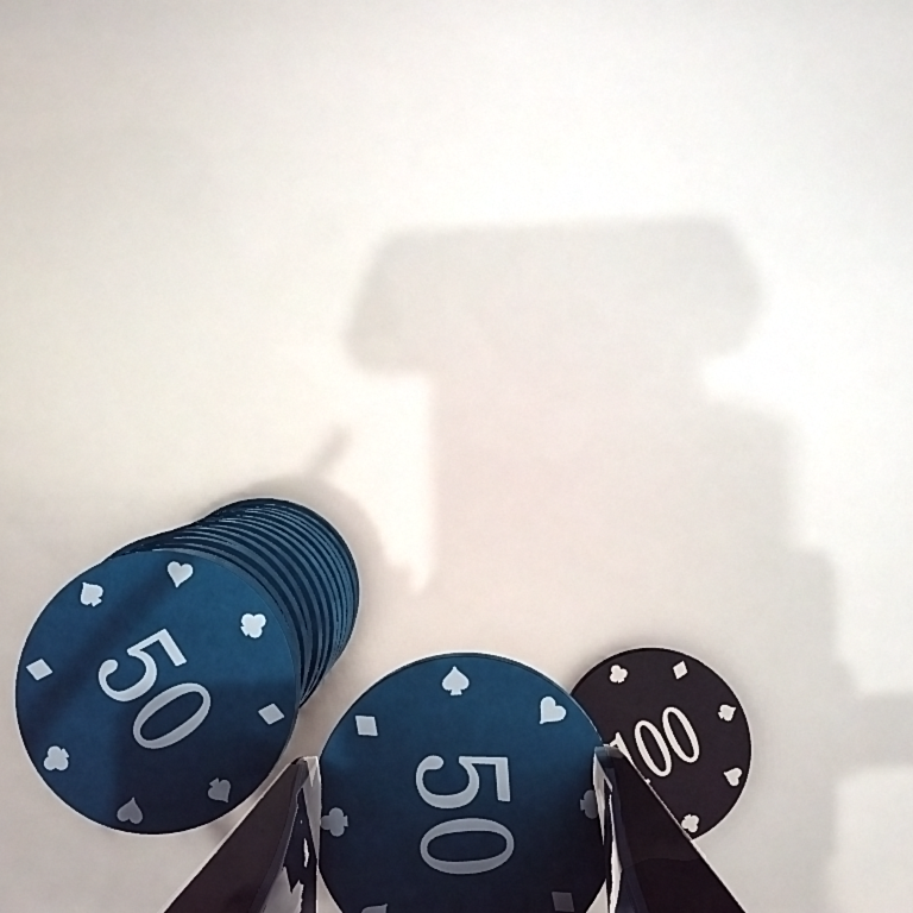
gripper-frame offset to the blue chip @ (x=298, y=531)	left 0.032 metres, up 0.006 metres, forward 0.056 metres
